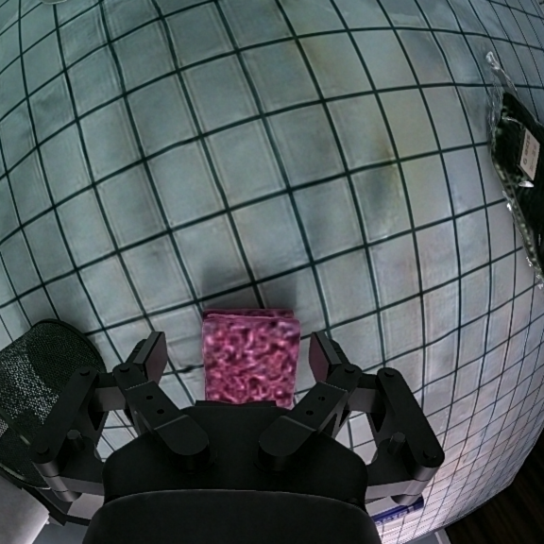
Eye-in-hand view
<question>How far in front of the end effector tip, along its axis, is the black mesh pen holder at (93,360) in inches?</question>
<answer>0.5</answer>
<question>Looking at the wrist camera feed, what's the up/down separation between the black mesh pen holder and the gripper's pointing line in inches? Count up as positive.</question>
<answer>-1.1</answer>
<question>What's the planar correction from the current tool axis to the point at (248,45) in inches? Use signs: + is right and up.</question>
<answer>[0.3, 7.2]</answer>
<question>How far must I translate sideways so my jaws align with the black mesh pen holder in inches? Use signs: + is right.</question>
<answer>-4.3</answer>
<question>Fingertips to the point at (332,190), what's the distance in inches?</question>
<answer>4.3</answer>
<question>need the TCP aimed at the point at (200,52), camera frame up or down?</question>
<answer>up</answer>
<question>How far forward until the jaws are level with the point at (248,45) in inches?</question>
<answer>0.7</answer>
